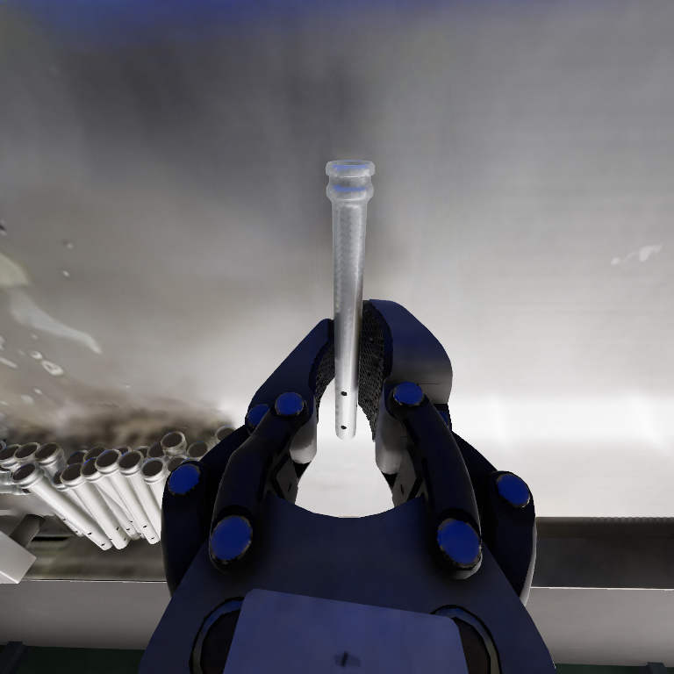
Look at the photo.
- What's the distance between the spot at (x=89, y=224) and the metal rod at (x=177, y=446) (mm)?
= 141
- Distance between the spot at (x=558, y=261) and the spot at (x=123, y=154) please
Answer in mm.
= 189
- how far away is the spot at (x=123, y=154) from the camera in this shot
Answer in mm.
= 119
